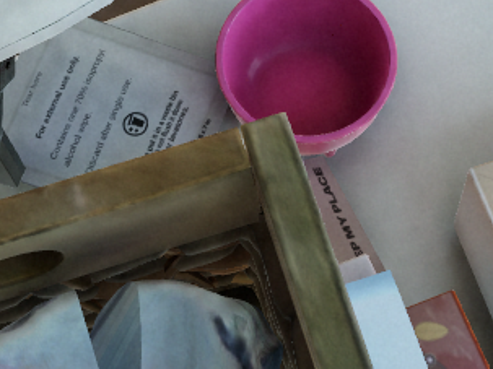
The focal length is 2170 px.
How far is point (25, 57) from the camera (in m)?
0.751
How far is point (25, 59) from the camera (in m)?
0.751
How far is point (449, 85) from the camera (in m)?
0.740
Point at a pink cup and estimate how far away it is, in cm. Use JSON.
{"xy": [313, 64], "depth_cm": 74.2}
